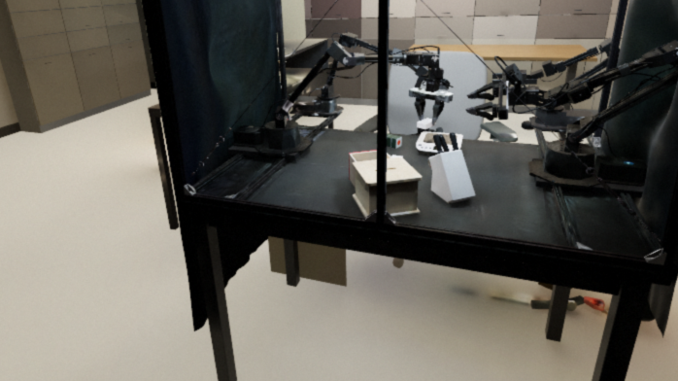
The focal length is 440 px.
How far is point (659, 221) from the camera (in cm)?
100.3
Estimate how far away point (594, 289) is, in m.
1.00
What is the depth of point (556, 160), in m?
1.28
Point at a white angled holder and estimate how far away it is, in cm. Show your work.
Position in the image: (452, 190)
Opposite edges: (441, 152), (456, 202)
Apparent size = sqrt((456 - 441)**2 + (202 - 152)**2) = 52 px
Real size ~ 14.3 cm
Depth = focal length * real size / apparent size = 440 * 14.3 / 52 = 121.0 cm
